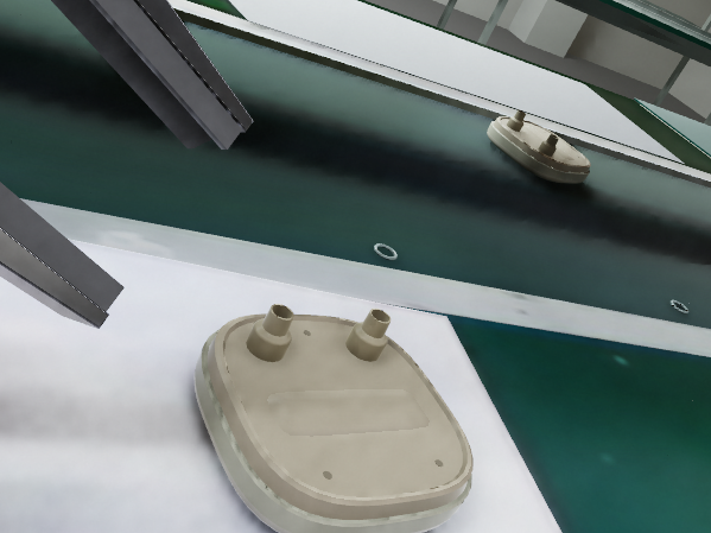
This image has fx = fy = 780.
What is the distance between the camera and the surface at 613,270 (centimeters)? -> 67.3 cm
Of the surface at 265,306 and the white rectangular sheet located at 406,49, which one is farther from the camera? -> the white rectangular sheet located at 406,49
Which is at less depth: the surface at 654,226 or the surface at 86,234? -> the surface at 86,234
